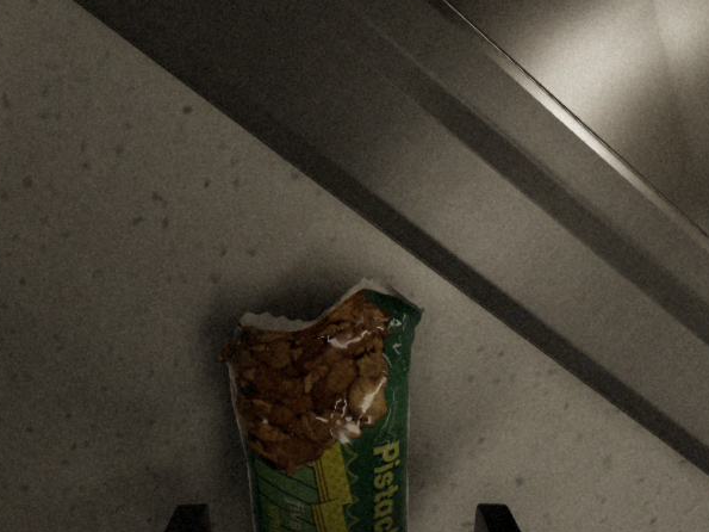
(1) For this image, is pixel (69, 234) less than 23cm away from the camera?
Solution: yes
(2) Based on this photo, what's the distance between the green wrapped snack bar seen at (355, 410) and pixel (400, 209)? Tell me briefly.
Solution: About 4.8cm apart.
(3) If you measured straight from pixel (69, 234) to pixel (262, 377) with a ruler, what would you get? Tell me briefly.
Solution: ~6.4cm
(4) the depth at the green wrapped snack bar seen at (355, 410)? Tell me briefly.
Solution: Around 8.0cm.
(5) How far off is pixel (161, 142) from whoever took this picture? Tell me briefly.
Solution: That's 9.1cm.
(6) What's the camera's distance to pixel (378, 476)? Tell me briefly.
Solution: Pixel (378, 476) sits about 8.5cm away.
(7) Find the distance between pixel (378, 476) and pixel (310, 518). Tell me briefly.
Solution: Roughly 1.9cm in a straight line.
